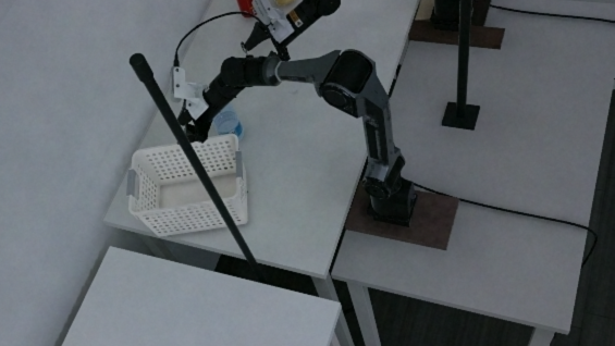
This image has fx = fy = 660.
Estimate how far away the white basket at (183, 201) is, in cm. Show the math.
Actual size ≈ 22.9 cm
Opposite edges: (138, 150), (186, 232)
Size in pixels = √((186 − 138)² + (232 − 150)²) = 95 px
Distance = focal length × actual size / size in pixels = 660 × 22.9 / 95 = 159.1 cm
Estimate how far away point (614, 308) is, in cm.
202.3
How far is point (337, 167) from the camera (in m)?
1.609
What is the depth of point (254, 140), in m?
1.703
